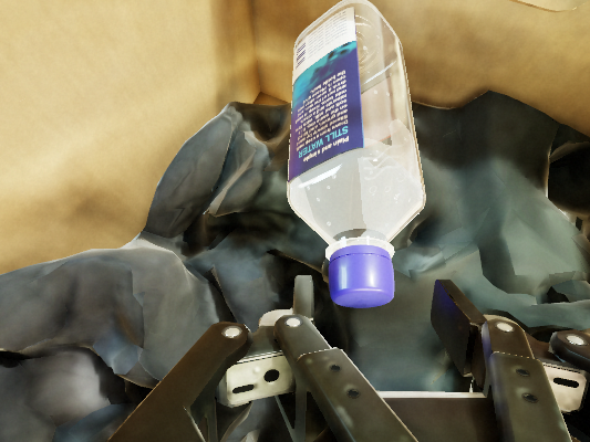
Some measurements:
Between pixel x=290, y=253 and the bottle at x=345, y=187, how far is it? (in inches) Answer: 2.9 inches
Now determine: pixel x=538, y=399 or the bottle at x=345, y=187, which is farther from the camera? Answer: the bottle at x=345, y=187
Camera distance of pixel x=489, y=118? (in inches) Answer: 9.8 inches
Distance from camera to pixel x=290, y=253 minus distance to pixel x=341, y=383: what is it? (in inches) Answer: 5.7 inches
